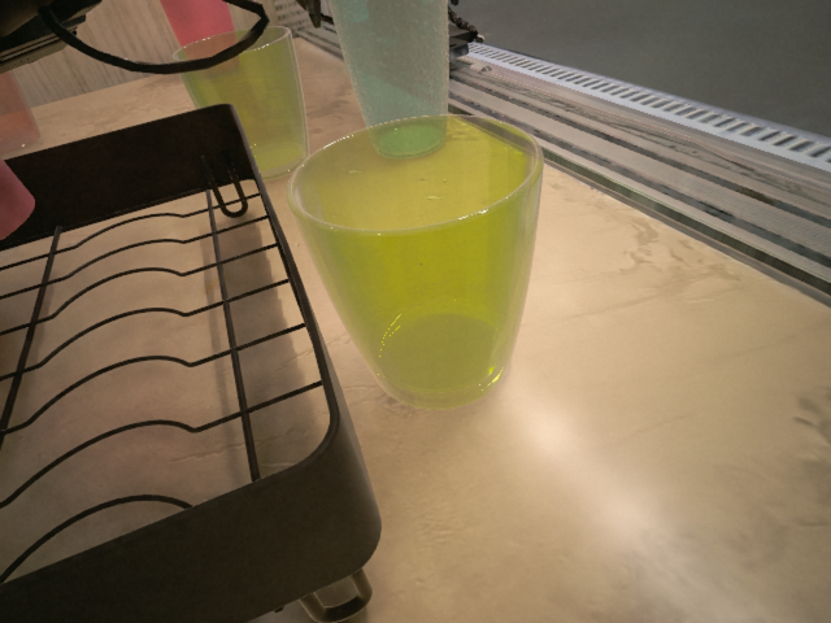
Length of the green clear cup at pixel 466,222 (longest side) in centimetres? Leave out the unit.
10.8
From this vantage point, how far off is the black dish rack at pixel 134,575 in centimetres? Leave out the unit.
10.1
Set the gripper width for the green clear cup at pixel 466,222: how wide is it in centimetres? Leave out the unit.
7.2
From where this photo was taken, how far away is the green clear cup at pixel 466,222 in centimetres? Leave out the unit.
13.5
